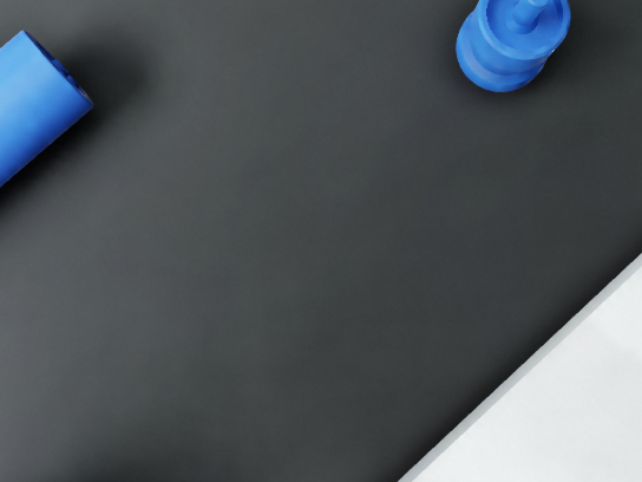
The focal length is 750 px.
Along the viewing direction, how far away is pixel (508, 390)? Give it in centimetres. 11.0
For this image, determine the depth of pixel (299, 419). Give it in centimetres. 11.6
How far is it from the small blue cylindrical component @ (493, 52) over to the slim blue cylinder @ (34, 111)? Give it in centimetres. 6.6
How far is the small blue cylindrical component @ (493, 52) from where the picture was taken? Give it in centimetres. 10.6
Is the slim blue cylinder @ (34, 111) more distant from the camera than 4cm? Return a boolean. True
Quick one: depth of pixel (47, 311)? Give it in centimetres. 11.7
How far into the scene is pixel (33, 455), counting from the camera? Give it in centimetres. 11.6
